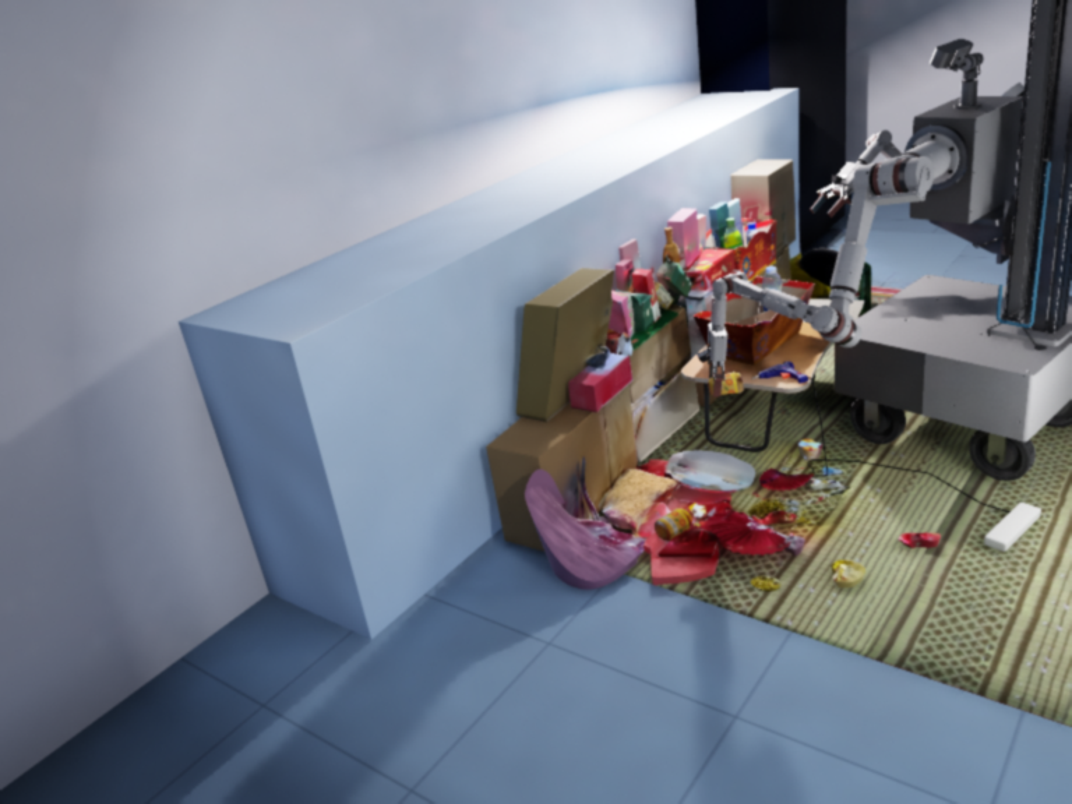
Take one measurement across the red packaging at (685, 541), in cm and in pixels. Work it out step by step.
Actual size ≈ 12.9 cm
Opposite edges: (668, 541), (717, 543)
Apparent size = √((717 - 668)² + (543 - 541)²) = 49 px
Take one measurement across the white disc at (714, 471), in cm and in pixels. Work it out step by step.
Actual size ≈ 27.7 cm
Opposite edges: (664, 471), (755, 471)
Apparent size = 755 - 664 = 91 px
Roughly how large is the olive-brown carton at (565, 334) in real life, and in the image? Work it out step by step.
Actual size ≈ 39.8 cm
Opposite edges: (560, 410), (570, 274)
Apparent size = √((570 - 560)² + (410 - 274)²) = 136 px
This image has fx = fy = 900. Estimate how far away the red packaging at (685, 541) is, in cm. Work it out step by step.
Depth = focal length · actual size / apparent size = 900 · 12.9 / 49 = 236.9 cm
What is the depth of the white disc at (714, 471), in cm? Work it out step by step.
Depth = focal length · actual size / apparent size = 900 · 27.7 / 91 = 274.0 cm
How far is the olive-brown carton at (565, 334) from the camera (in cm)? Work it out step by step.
Depth = focal length · actual size / apparent size = 900 · 39.8 / 136 = 263.4 cm
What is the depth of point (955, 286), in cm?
284.9
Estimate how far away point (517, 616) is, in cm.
234.2
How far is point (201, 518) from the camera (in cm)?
236.9
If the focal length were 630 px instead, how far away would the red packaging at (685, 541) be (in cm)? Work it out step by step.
Depth = focal length · actual size / apparent size = 630 · 12.9 / 49 = 165.9 cm
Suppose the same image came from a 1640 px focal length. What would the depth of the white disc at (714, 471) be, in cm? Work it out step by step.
Depth = focal length · actual size / apparent size = 1640 · 27.7 / 91 = 499.2 cm
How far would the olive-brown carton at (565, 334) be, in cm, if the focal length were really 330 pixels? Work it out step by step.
Depth = focal length · actual size / apparent size = 330 · 39.8 / 136 = 96.6 cm
